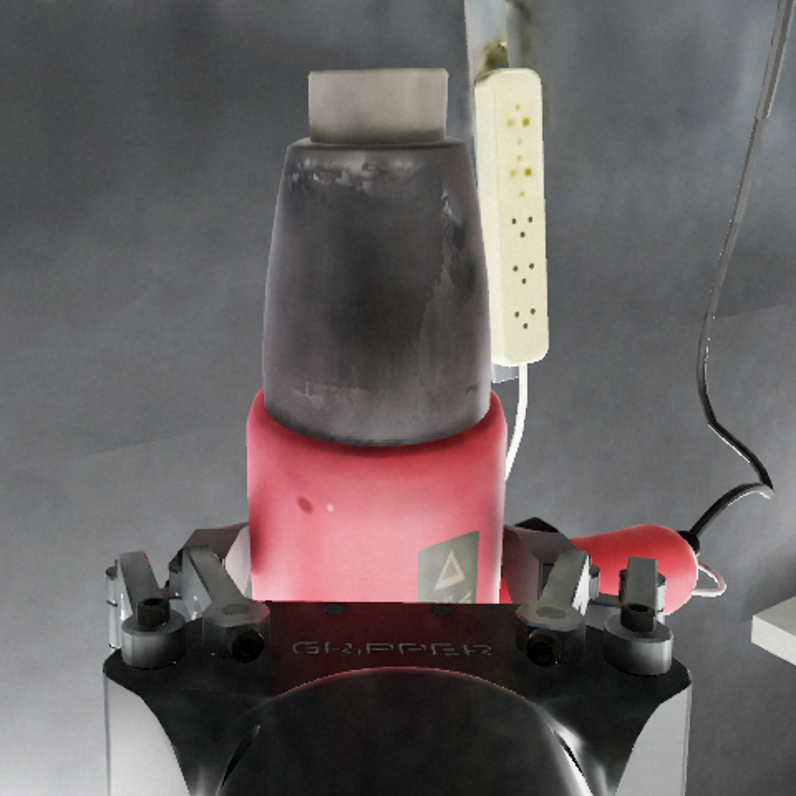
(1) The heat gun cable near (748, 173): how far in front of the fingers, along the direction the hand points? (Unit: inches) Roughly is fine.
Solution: About 3 inches.
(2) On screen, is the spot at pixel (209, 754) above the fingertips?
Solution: No.
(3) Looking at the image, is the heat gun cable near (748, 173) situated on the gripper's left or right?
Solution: Right.
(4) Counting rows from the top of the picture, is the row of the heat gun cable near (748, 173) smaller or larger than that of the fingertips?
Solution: Smaller.
